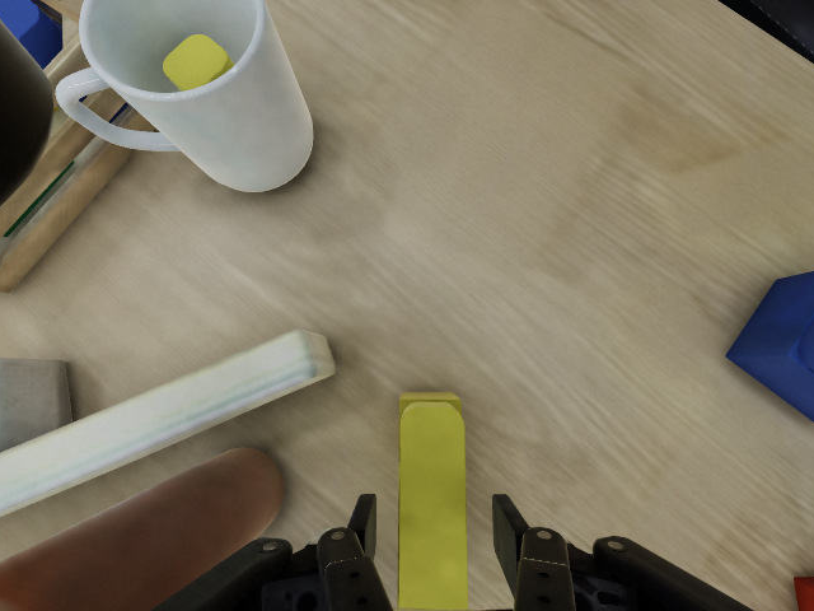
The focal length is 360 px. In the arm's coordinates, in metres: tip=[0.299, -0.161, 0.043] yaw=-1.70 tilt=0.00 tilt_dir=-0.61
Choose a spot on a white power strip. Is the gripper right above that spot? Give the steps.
White power strip: pixel (89, 456)
Going straight down, the gripper lands at: (431, 498)
Offset right in the picture ~ -0.155 m
Offset up in the picture ~ 0.021 m
Picture right, in the arm's axes = (cos(yaw), sin(yaw)) = (cos(-1.70), sin(-1.70)) = (-0.129, -0.992)
Picture up, in the arm's axes = (-sin(yaw), cos(yaw)) = (0.992, -0.129)
Move = offset right * picture right + offset up * picture up = -0.155 * (-0.129, -0.992) + 0.021 * (0.992, -0.129) = (0.041, 0.151) m
Target = tip + move = (0.299, -0.161) + (0.041, 0.151) = (0.340, -0.010) m
Length of the move = sqrt(0.041**2 + 0.151**2) = 0.156 m
Lined up (within 0.02 m)? 0.156 >= 0.02, so no
